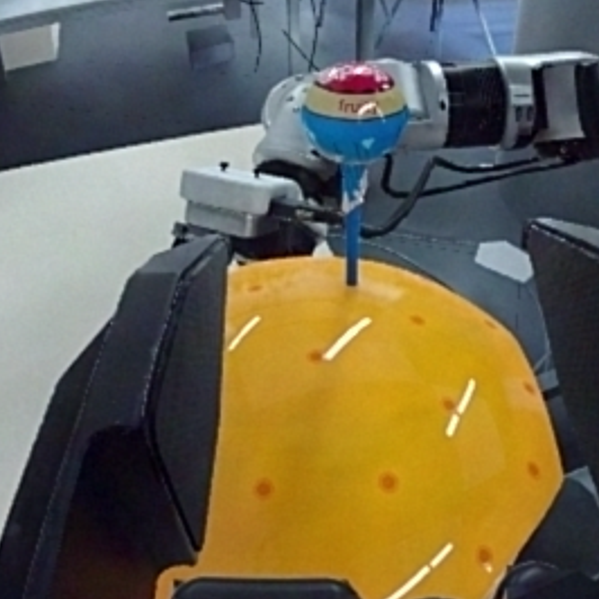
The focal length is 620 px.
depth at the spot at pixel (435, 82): 36.4cm
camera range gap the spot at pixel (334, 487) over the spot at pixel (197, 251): 5.4cm
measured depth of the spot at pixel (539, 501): 15.6cm
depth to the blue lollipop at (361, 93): 13.2cm
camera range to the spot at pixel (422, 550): 14.0cm
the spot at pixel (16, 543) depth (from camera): 5.3cm
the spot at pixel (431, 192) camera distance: 40.8cm
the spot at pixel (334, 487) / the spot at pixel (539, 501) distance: 5.9cm
